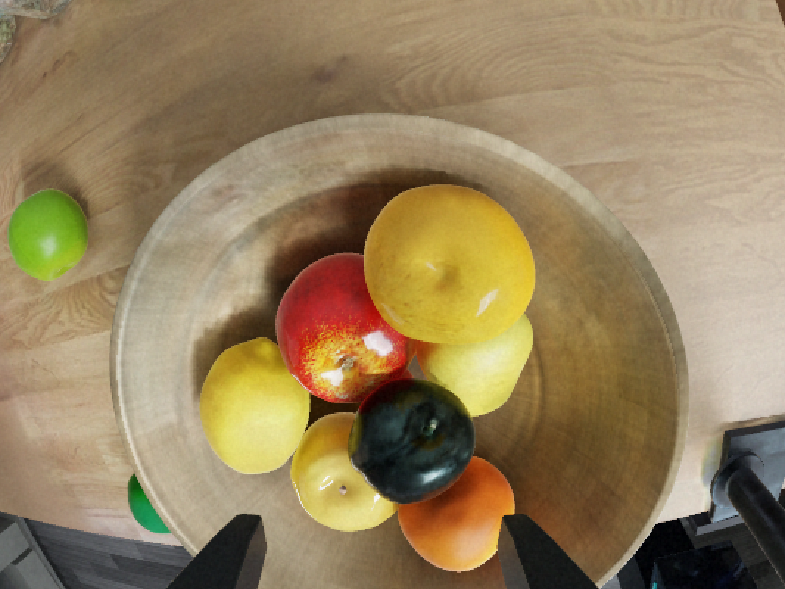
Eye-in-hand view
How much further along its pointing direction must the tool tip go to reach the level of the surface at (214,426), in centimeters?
10.4 centimeters.
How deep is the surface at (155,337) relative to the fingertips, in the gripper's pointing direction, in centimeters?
12.0 centimeters.
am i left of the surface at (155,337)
Nope.
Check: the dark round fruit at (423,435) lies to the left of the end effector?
Nope.
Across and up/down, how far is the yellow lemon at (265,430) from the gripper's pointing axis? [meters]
0.064 meters to the left / 0.012 meters down.
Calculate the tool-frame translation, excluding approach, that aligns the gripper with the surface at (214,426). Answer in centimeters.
9.4 centimeters to the left / 1.0 centimeters down.
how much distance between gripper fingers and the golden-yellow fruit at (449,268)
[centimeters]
10.8 centimeters.
